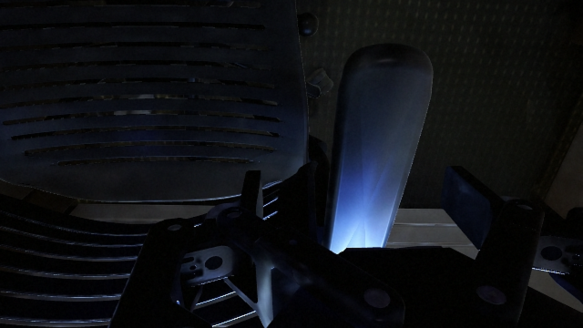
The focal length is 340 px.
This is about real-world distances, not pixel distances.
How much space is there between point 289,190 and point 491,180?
99.4 centimetres

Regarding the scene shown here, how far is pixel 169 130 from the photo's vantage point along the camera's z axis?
0.529 metres

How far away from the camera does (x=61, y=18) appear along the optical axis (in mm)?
441

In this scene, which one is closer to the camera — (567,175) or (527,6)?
(527,6)

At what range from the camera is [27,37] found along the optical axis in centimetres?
44.5

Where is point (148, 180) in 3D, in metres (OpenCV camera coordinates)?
(-0.228, 0.027, 0.543)

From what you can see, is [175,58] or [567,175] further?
[567,175]

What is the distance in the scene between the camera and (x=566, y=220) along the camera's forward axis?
0.115 m

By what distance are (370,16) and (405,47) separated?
30.41 inches

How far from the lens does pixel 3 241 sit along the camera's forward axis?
384 mm

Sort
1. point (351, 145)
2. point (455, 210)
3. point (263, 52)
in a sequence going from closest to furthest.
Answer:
1. point (455, 210)
2. point (351, 145)
3. point (263, 52)

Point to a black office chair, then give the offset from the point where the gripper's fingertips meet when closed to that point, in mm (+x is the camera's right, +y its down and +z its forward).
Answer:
[393, 118], offset (30, -32, 23)

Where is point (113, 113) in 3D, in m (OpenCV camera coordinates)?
(-0.511, -0.145, 0.973)

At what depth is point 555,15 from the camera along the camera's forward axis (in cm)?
88.0

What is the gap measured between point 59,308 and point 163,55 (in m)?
0.331

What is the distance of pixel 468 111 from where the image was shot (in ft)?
3.281

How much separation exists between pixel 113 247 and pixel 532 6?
107.7 centimetres

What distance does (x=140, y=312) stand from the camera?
76 mm
